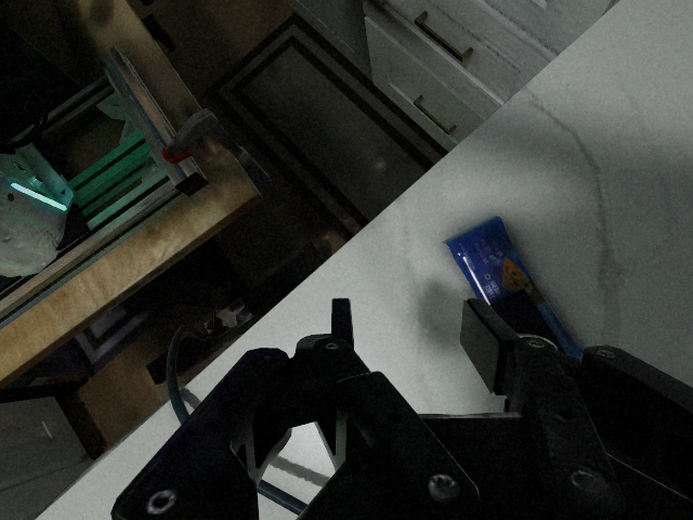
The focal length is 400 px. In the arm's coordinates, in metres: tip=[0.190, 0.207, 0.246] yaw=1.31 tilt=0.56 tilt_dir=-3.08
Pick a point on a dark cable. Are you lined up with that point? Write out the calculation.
Dark cable: pixel (170, 385)
Going straight down, the gripper lands at: (406, 329)
Gap right in the picture ≈ -0.201 m
Gap up in the picture ≈ -0.045 m
Picture right, in the arm's axes = (cos(yaw), sin(yaw)) = (cos(1.31), sin(1.31)) = (0.258, 0.966)
Picture up, in the arm's axes = (-sin(yaw), cos(yaw)) = (-0.966, 0.258)
Move = gap right * picture right + gap up * picture up = -0.201 * (0.258, 0.966) + (-0.045) * (-0.966, 0.258) = (-0.008, -0.206) m
New position = tip + move = (0.190, 0.207) + (-0.008, -0.206) = (0.182, 0.001) m
Length of the move = sqrt((-0.008)^2 + (-0.206)^2) = 0.206 m
Lined up (within 0.02 m)? 0.206 >= 0.02, so no
